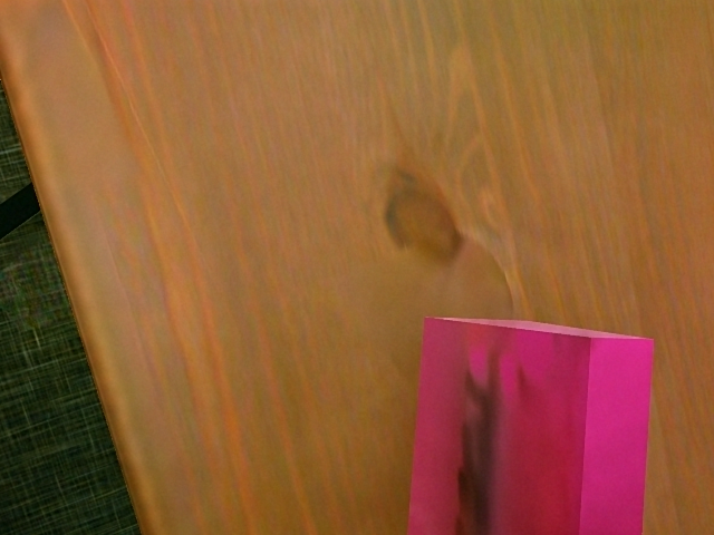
<question>What is the depth value of the surface at (404, 262)?</question>
<answer>23.1 cm</answer>
<question>From where this photo was taken, how far away is the surface at (548, 309)?</question>
<answer>24.8 cm</answer>
<question>Straight-line distance, the surface at (548, 309) to the surface at (126, 234)?</question>
<answer>13.9 cm</answer>
<question>the surface at (47, 246) vs the surface at (126, 234), which is further away</question>
<answer>the surface at (47, 246)</answer>
<question>Please estimate how far the surface at (676, 242) lies from the surface at (23, 256).</question>
<answer>79.9 cm</answer>
<question>If I drew a straight line from the surface at (404, 262) to the surface at (47, 246), how long would it be?</question>
<answer>76.0 cm</answer>
<question>which of the surface at (23, 256) and the surface at (676, 242) does the camera see from farther away</question>
<answer>the surface at (23, 256)</answer>
<question>How far is the surface at (299, 482) from where the picture was taken?</question>
<answer>22.5 cm</answer>
